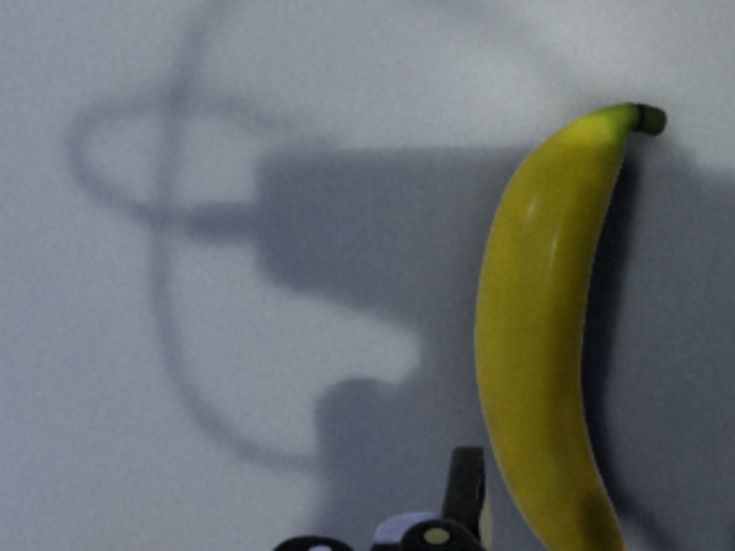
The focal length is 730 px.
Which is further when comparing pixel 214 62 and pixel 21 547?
pixel 21 547

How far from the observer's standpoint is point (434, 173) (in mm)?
250

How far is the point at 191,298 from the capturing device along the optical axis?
0.274 meters

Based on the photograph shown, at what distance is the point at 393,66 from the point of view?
24.5 centimetres

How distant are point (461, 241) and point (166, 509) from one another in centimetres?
16.9

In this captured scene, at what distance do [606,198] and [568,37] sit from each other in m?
0.060

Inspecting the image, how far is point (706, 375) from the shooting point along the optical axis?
0.812ft

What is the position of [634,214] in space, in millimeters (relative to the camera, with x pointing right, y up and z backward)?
(92, 22, -241)

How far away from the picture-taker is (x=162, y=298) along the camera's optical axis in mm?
276

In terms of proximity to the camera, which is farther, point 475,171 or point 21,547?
point 21,547

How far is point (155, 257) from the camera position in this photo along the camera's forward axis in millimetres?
273

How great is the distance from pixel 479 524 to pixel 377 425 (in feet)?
0.501

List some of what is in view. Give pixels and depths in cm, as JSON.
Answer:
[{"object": "yellow banana", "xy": [534, 357], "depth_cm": 21.9}]

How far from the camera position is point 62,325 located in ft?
0.939

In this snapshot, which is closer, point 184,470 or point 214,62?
point 214,62

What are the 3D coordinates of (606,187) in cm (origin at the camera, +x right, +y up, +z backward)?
(7.4, 2.8, -21.7)

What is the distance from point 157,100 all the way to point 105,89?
2.3cm

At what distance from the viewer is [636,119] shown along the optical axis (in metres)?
0.222
